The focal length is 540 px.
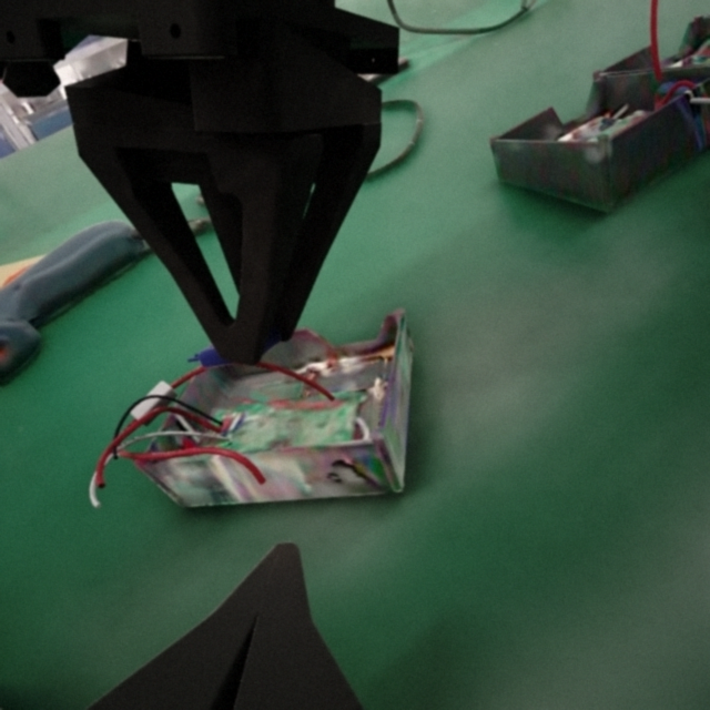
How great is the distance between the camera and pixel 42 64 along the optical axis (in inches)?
7.08

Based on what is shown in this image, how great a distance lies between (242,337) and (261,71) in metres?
0.083

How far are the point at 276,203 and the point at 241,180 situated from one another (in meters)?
0.010

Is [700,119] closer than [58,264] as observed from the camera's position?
Yes

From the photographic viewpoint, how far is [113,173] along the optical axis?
14.8 cm

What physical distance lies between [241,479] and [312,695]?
135mm

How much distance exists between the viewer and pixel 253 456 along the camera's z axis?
0.178m

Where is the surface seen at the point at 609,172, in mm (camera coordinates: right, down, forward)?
(121, -87, 257)

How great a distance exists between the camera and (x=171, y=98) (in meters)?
0.154

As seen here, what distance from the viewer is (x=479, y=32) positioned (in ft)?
1.883

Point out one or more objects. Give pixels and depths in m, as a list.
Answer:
- dark cord (406,151): 0.393 m

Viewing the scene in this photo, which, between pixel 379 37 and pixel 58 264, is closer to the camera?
pixel 379 37

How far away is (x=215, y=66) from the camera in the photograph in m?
0.114

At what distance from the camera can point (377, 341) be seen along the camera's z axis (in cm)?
23.6

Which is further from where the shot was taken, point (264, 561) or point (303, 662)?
point (264, 561)

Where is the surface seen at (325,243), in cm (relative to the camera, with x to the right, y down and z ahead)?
(-1.0, -3.7, 17.8)

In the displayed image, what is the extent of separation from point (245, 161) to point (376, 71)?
81mm

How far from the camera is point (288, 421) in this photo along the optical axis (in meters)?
0.213
